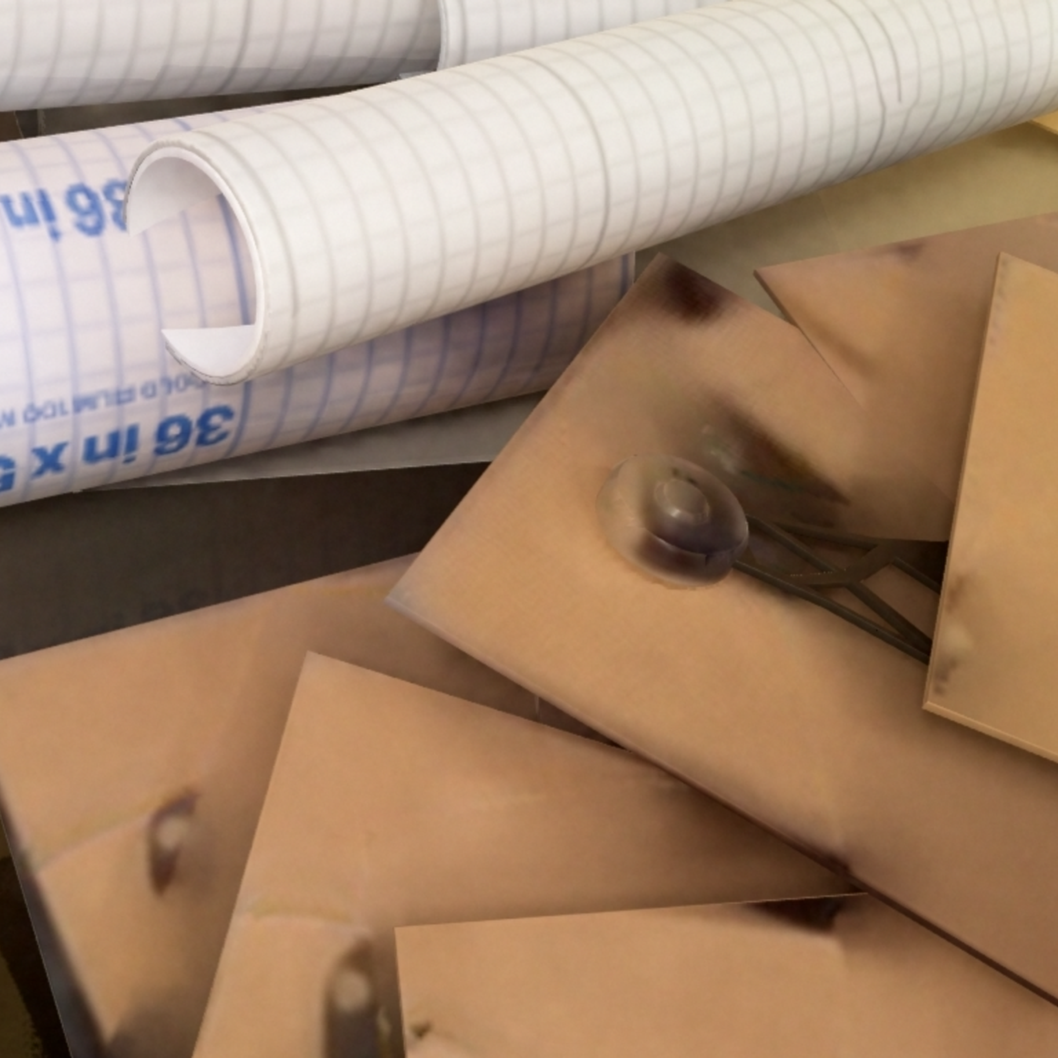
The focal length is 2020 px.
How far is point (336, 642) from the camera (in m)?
0.43
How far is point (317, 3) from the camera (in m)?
0.49
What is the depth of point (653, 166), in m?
0.47
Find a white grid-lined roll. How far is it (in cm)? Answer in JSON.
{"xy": [830, 101], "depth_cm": 50.7}
